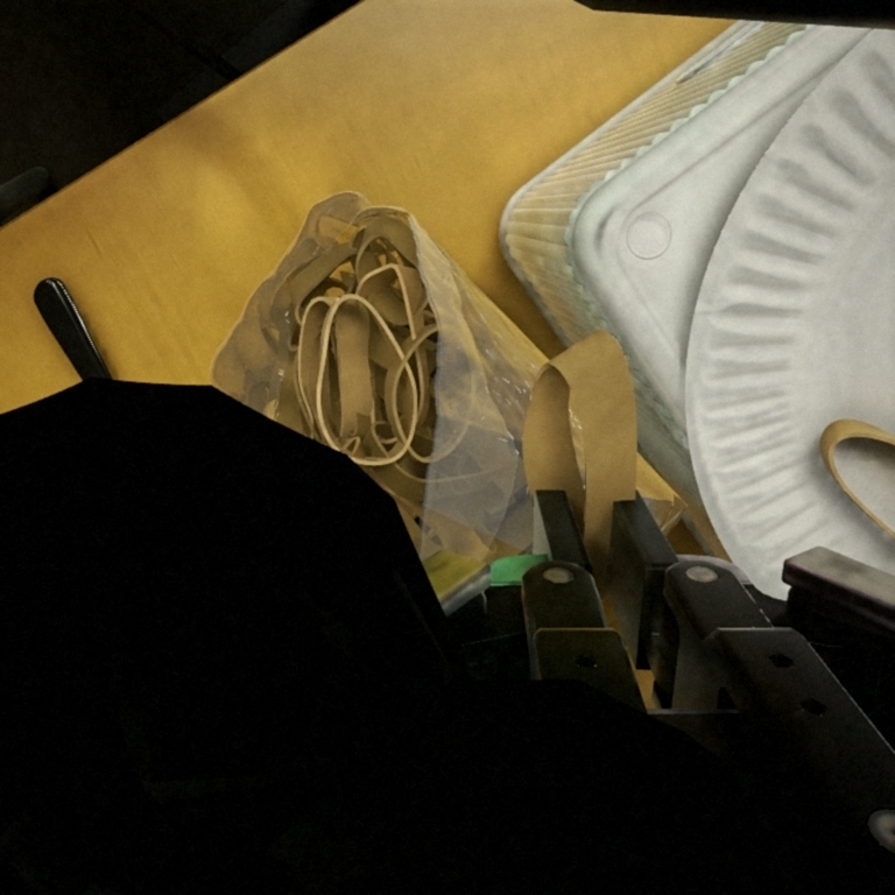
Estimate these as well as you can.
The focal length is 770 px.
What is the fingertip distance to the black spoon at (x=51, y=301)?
Around 318 mm, I'd say.
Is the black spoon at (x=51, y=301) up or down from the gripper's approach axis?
Shift up.
